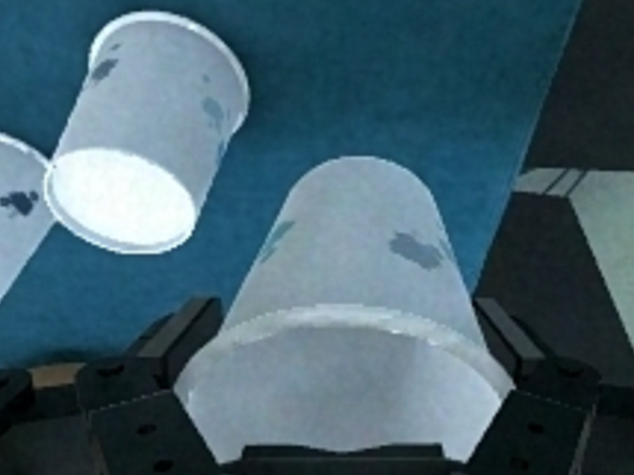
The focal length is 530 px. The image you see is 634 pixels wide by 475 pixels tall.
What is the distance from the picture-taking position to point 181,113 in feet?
0.69

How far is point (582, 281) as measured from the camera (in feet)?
2.18

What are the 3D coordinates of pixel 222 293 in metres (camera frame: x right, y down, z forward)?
(-0.064, 0.041, 0.388)

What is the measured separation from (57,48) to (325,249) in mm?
205

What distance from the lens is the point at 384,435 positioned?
0.14 m

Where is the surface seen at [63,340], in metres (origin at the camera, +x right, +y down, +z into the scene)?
(-0.195, 0.082, 0.440)

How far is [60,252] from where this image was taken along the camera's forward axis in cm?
36.1

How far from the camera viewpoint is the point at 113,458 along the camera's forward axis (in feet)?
0.23

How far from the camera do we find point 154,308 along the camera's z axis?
15.90 inches

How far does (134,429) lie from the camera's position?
77mm

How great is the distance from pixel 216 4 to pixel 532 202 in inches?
25.37

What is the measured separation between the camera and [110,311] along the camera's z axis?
16.07 inches

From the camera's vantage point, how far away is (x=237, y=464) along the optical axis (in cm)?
7.8

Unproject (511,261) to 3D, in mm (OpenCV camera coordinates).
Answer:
(260, 32, 676)
